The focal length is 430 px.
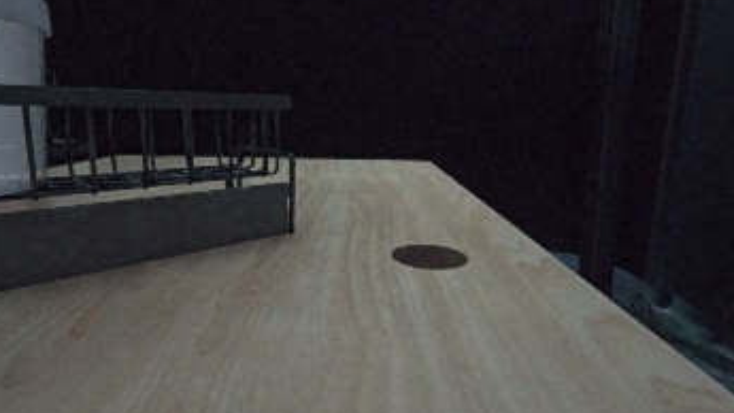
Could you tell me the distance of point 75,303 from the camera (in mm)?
208

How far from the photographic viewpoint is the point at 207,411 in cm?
13.8

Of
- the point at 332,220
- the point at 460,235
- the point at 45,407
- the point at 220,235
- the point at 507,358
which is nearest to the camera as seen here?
the point at 45,407

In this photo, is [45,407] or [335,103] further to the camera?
[335,103]

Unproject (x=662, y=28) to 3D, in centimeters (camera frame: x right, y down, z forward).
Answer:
(87.1, -52.5, 125.3)

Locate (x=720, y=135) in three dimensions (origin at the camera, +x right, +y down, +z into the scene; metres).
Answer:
(1.048, -0.213, 1.280)

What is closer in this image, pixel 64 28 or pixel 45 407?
pixel 45 407

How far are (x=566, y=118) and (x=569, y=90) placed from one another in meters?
0.095

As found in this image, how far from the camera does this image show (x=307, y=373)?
0.520 ft

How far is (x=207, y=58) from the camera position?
5.206 ft

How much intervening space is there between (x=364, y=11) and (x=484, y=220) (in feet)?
4.187

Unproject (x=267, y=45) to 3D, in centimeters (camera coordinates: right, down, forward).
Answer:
(-36.6, -58.6, 153.1)

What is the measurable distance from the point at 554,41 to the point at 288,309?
5.127 feet

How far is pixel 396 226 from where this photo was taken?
35.7 centimetres

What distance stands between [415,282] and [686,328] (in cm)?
164.5

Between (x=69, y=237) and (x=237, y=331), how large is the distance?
0.121 metres

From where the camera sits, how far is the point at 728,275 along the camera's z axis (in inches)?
49.55

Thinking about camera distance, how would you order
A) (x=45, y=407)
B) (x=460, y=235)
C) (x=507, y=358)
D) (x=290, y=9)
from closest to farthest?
(x=45, y=407), (x=507, y=358), (x=460, y=235), (x=290, y=9)

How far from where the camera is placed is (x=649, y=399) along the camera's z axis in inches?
5.90

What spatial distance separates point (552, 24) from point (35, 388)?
165.9cm

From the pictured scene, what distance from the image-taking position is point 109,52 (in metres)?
1.634

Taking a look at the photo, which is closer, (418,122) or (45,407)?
(45,407)

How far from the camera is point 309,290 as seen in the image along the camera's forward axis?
22.9cm
